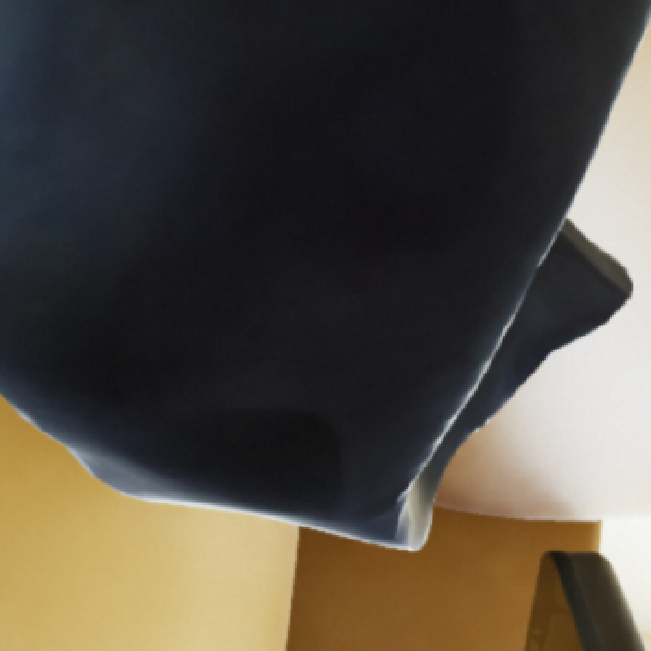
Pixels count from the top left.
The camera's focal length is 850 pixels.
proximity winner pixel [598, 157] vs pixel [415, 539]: Pixel [415, 539].
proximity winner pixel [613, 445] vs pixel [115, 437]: Pixel [115, 437].
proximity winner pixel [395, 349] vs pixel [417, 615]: Pixel [395, 349].
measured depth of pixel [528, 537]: 78.0 cm.
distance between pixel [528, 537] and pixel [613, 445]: 19.6 cm.
